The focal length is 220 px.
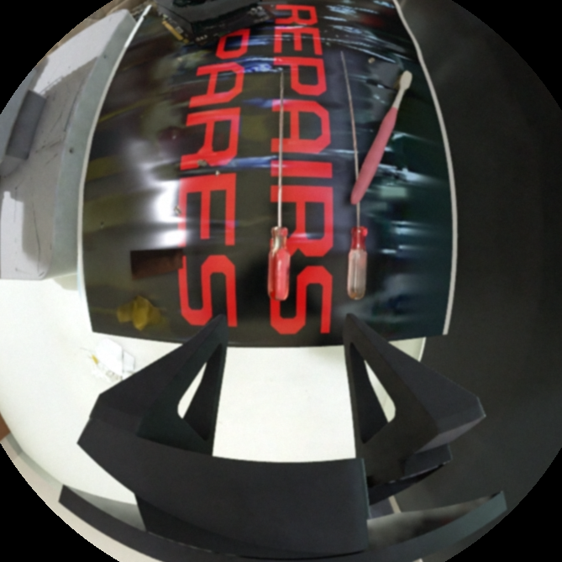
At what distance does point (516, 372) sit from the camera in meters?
0.136

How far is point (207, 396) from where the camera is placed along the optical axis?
9.0cm

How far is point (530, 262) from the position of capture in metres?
0.129

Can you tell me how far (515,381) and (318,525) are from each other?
11.35 inches

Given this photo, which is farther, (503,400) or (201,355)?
(503,400)

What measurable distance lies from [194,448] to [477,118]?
1.372ft

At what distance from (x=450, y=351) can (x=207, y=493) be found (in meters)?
0.370

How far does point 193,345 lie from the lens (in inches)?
3.05

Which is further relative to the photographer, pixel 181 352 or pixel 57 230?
pixel 57 230

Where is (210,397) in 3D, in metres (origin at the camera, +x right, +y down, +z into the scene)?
(-0.032, 0.053, 0.090)

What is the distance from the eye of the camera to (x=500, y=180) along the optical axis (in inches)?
6.17

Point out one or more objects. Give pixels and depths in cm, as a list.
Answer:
- yellow crumpled tape [128,312]: 18.1 cm
- clear handled screwdriver [356,272]: 16.7 cm
- red handled screwdriver [278,258]: 16.3 cm

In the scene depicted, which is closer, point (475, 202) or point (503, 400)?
point (503, 400)

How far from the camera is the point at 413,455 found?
4.4cm

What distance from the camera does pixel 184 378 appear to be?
2.50 inches

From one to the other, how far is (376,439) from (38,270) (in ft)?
1.215

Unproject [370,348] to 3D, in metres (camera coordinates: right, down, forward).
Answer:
(0.033, 0.025, 0.076)

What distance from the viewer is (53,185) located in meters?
0.154
